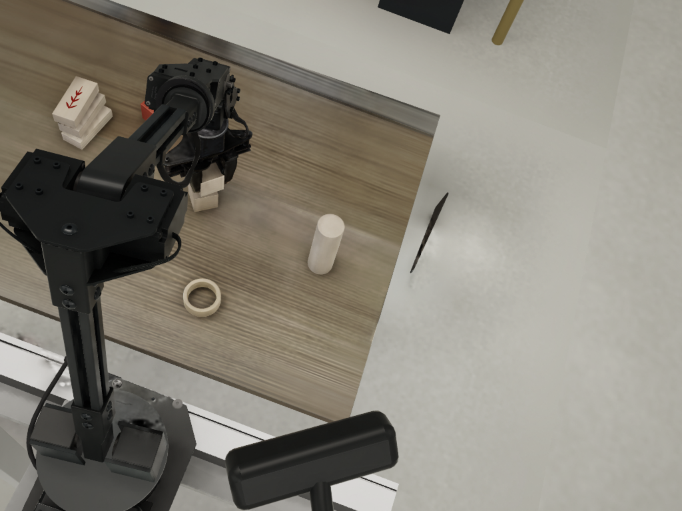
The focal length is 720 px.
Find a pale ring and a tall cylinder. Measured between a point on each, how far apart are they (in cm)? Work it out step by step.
Pale ring: at (217, 303), depth ≈ 77.9 cm
Tall cylinder: at (327, 235), depth ≈ 75.3 cm
Offset across the image ≈ 14.0 cm
Depth offset = 77.9 − 75.3 = 2.6 cm
Straight-line distance = √(offset across the image² + depth offset²) = √(14.0² + 2.6²) = 14.2 cm
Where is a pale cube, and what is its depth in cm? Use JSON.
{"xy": [207, 200], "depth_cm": 83.0}
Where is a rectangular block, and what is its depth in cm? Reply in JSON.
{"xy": [102, 100], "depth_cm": 86.3}
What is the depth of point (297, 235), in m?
0.851
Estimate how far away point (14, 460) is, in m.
0.995
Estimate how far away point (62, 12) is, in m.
0.948
